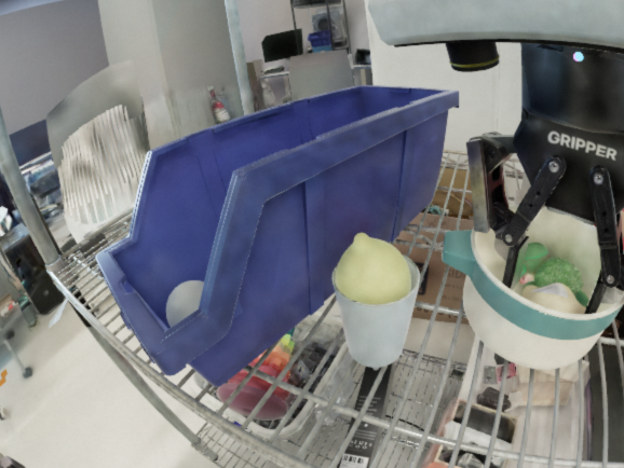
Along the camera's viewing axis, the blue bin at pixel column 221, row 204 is 0.271 meters out.
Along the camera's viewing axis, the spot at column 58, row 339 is 1.150 meters out.
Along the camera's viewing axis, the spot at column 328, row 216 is 0.201 meters out.
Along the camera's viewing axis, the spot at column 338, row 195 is 0.200 meters out.
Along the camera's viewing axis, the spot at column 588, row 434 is 0.333 meters out.
